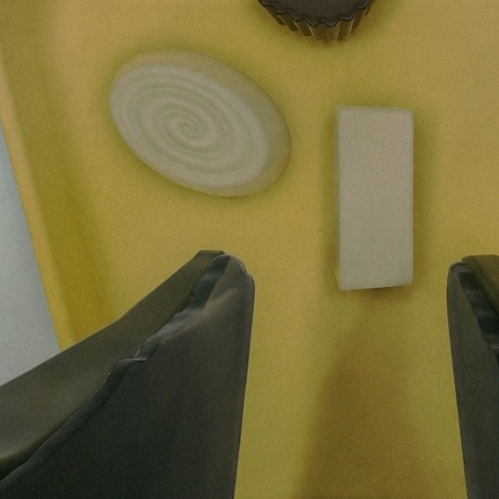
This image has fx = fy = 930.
**Question:** In which lateral direction, left or right, does the white oval chocolate at (184, 94) sit relative to the gripper?
**Answer:** Left

**Question:** left or right of the jaws: the surface at (419, 334)
**Answer:** Right

**Question:** Please report the left/right offset of the surface at (332, 159) from the gripper.
**Answer:** Left: 0.4 centimeters

